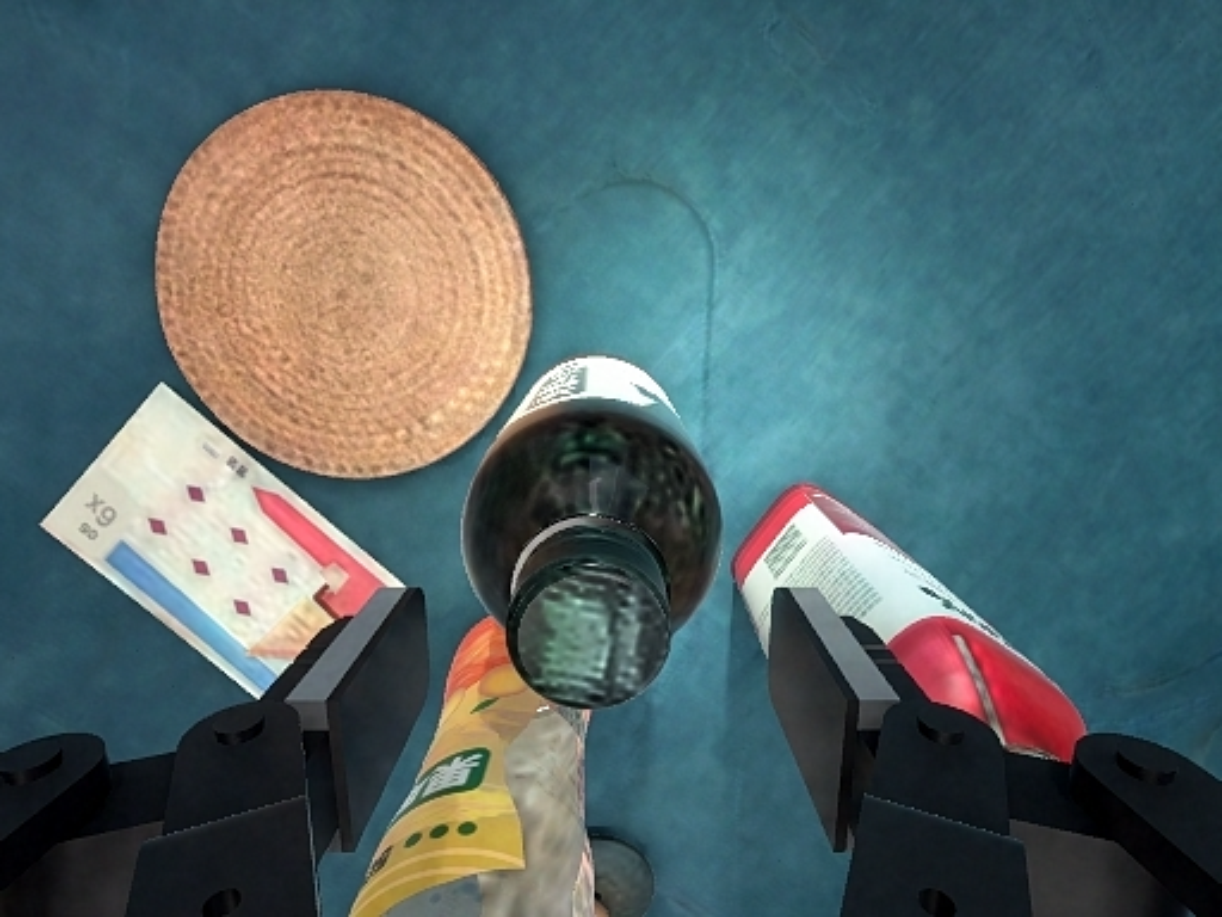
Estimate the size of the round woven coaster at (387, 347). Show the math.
True span ≈ 15.6 cm
Edges: (343, 90), (343, 477)
Apparent span = 477 - 90 = 387 px
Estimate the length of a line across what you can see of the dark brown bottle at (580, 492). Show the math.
True span ≈ 5.7 cm
Edges: (470, 489), (717, 496)
Apparent span = √((717 - 470)² + (496 - 489)²) = 247 px
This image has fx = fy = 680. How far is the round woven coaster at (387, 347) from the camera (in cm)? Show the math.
Distance from the camera = focal length · true span / apparent span = 680 · 15.6 / 387 = 27.4 cm
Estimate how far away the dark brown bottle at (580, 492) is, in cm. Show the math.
Distance from the camera = focal length · true span / apparent span = 680 · 5.7 / 247 = 15.7 cm
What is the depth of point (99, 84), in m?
0.270
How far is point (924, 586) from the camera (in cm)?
20.4
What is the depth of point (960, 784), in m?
0.068
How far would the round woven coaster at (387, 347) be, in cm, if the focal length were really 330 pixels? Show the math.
Distance from the camera = focal length · true span / apparent span = 330 · 15.6 / 387 = 13.3 cm
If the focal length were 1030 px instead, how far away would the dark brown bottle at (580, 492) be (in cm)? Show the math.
Distance from the camera = focal length · true span / apparent span = 1030 · 5.7 / 247 = 23.8 cm
